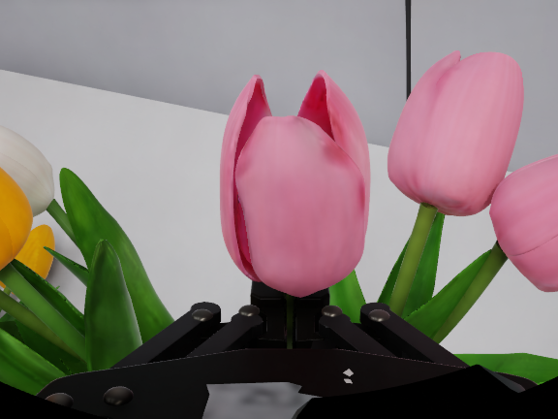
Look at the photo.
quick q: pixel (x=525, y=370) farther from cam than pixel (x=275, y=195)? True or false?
True.

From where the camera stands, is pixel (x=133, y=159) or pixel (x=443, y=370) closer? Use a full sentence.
Between pixel (x=443, y=370) and pixel (x=133, y=159), the nearer to the camera turns out to be pixel (x=443, y=370).

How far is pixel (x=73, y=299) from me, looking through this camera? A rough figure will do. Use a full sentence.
The camera is separated from pixel (x=73, y=299) by 22 inches.

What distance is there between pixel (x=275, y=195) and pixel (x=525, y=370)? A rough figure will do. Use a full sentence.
Pixel (x=275, y=195) and pixel (x=525, y=370) sit about 5 inches from each other.

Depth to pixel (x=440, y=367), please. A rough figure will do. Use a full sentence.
Pixel (x=440, y=367) appears at a camera distance of 6 inches.

